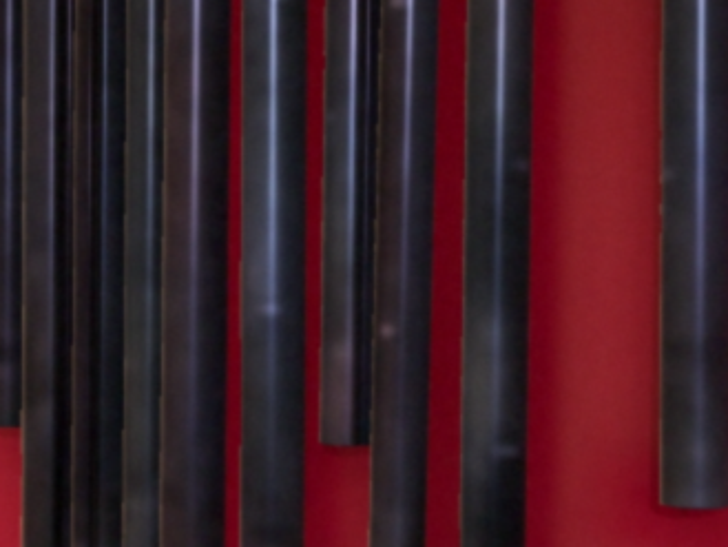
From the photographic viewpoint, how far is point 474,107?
0.858 feet

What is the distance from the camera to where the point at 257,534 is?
0.918 ft

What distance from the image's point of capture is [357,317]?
0.274 m

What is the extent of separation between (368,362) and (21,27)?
0.100 metres

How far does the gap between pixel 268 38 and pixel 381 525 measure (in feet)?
0.286

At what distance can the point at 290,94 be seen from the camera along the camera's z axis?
11.06 inches

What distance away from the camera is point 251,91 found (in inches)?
11.07

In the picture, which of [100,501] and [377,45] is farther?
[100,501]

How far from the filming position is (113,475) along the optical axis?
0.299 metres

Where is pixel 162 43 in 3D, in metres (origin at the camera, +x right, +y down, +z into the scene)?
(-0.038, -0.043, 0.296)

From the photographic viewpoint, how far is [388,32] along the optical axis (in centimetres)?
27.0

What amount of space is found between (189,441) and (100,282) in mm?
36

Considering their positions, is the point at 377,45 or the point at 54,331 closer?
the point at 377,45

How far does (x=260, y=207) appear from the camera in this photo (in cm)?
28.0

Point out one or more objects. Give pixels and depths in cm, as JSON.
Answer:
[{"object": "black bar", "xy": [510, 142], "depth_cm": 26.0}]

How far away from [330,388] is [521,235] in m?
0.043

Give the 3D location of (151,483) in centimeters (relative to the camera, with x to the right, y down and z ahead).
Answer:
(-4.0, 3.9, 29.5)
